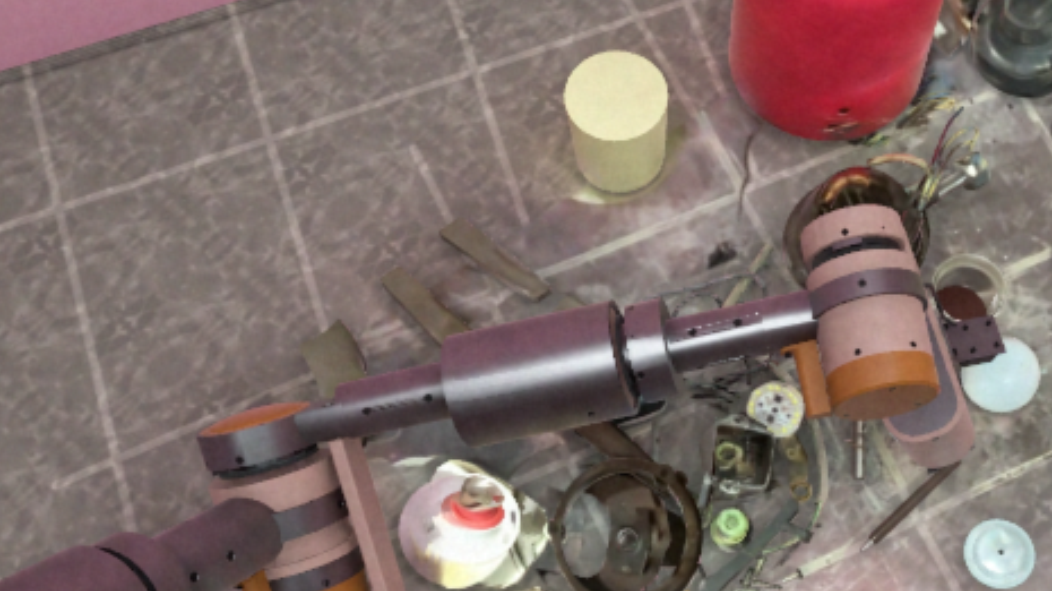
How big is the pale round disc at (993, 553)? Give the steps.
True size: about 4.9 cm
Edge pixels: (964, 553), (1033, 553)
Size in pixels = 1033 - 964 = 69 px
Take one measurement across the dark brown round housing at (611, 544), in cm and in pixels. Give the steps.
True size: about 10.1 cm
Edge pixels: (559, 563), (698, 514)
Size in pixels = sqrt((698 - 559)^2 + (563 - 514)^2) = 147 px
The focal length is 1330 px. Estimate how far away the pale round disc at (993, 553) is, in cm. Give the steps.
Distance from the camera = focal length * true size / size in pixels = 1330 * 4.9 / 69 = 94.4 cm
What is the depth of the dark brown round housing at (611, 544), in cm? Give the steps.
Distance from the camera = focal length * true size / size in pixels = 1330 * 10.1 / 147 = 91.4 cm
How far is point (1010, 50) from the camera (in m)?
1.05
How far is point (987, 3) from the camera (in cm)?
106.9
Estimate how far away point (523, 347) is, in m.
0.66
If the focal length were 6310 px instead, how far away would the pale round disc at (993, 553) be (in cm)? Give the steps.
Distance from the camera = focal length * true size / size in pixels = 6310 * 4.9 / 69 = 448.1 cm
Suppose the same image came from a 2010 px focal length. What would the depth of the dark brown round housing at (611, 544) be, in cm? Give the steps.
Distance from the camera = focal length * true size / size in pixels = 2010 * 10.1 / 147 = 138.1 cm
